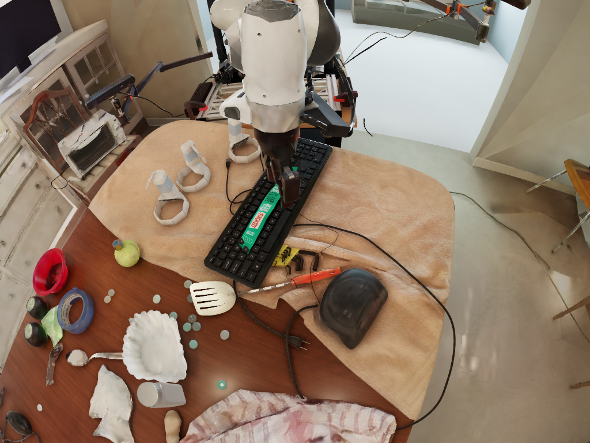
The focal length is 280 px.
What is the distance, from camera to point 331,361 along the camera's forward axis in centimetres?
48.2

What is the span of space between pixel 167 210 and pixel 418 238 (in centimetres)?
62.7

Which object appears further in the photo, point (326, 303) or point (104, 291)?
point (104, 291)

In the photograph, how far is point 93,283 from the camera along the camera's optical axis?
58.5 centimetres

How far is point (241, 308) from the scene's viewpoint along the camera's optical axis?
54.8 centimetres

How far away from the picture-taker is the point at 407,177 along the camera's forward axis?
710 millimetres

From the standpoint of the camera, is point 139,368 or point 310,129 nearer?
point 139,368

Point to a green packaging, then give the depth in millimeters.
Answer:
(252, 230), 600 millimeters

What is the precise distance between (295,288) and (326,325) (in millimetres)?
102

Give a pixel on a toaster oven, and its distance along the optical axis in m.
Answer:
(91, 149), 1.213 m

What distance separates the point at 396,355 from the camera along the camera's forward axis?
0.471 meters

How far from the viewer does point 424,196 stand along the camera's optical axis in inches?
26.53

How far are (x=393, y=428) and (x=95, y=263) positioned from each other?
2.589ft

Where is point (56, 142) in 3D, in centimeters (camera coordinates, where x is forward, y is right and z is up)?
(125.0, -146.7, 48.4)

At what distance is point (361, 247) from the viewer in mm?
606

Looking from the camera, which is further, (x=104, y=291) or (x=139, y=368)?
(x=104, y=291)

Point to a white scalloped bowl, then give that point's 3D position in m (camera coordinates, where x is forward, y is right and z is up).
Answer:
(161,340), at (0.510, -0.280, -0.248)

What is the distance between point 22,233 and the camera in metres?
1.195

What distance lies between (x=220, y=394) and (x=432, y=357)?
416mm

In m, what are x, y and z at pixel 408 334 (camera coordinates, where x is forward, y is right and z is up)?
(0.489, 0.221, -0.220)
